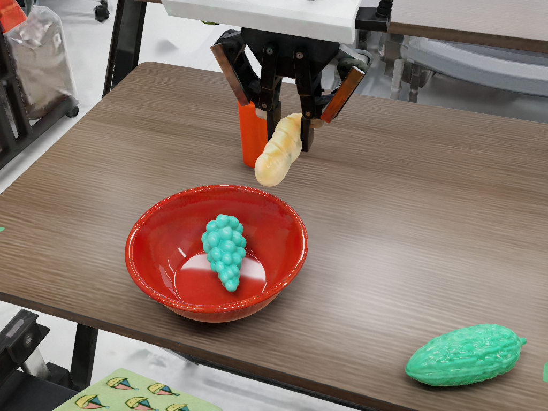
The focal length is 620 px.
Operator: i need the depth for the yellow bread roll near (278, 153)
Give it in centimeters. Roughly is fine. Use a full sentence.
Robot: From the lens, the yellow bread roll near (278, 153) is about 53 centimetres away.
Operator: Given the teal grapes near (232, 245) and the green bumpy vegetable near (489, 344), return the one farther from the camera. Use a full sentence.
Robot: Between the teal grapes near (232, 245) and the green bumpy vegetable near (489, 344), the greater distance from the camera belongs to the teal grapes.
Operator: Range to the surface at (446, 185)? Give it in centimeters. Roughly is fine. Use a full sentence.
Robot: Relative to the camera, the surface at (446, 185) sits at a depth of 68 centimetres.
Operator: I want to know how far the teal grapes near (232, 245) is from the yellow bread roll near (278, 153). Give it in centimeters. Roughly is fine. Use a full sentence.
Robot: A straight line from the teal grapes near (232, 245) to the yellow bread roll near (278, 153) would be 10 centimetres long.
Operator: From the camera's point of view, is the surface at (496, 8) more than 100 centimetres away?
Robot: no
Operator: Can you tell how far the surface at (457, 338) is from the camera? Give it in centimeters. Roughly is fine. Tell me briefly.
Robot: The surface at (457, 338) is at a depth of 48 centimetres.
